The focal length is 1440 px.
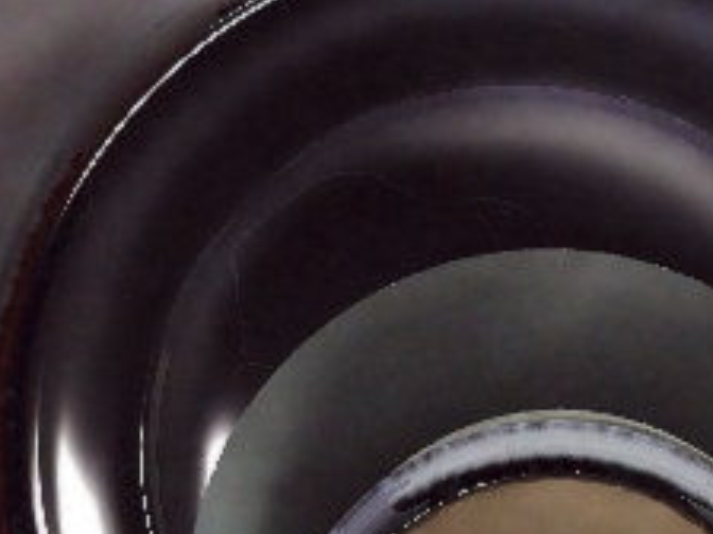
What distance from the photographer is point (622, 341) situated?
0.449ft

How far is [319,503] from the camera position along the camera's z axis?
0.457 ft

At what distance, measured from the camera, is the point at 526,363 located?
13.7 centimetres

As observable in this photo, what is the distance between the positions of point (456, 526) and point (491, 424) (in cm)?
1.0

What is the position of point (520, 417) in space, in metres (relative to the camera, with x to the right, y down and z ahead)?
(0.013, 0.012, 0.117)

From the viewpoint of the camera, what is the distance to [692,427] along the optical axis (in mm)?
136

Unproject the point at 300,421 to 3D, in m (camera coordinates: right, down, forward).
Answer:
(-0.005, 0.015, 0.140)

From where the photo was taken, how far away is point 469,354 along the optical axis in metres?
0.138

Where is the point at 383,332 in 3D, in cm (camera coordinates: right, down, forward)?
(0.3, 0.6, 14.0)

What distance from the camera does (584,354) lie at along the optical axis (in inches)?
5.39

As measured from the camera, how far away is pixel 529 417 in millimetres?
117

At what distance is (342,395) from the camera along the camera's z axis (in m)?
0.140

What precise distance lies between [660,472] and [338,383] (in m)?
0.040

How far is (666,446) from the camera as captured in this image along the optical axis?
111 millimetres
